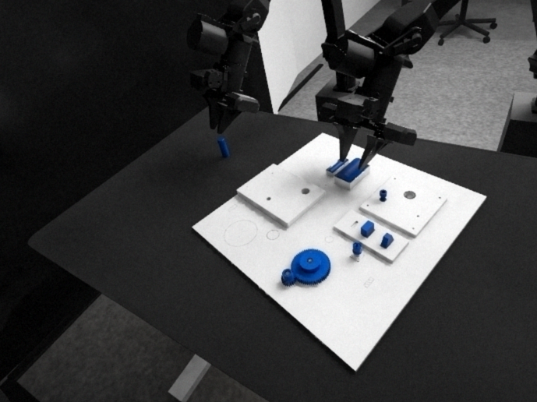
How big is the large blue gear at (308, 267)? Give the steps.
Real size ≈ 6.0 cm
Edge pixels: (295, 274), (328, 258)
Size in the image = √((328 - 295)² + (274 - 258)²) = 37 px
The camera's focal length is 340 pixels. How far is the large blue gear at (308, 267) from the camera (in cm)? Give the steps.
Depth = focal length × real size / size in the image = 340 × 6.0 / 37 = 55.1 cm
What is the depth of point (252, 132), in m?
0.89
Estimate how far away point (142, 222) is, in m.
0.69
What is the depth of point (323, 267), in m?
0.53
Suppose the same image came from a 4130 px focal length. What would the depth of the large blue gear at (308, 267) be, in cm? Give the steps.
Depth = focal length × real size / size in the image = 4130 × 6.0 / 37 = 669.7 cm
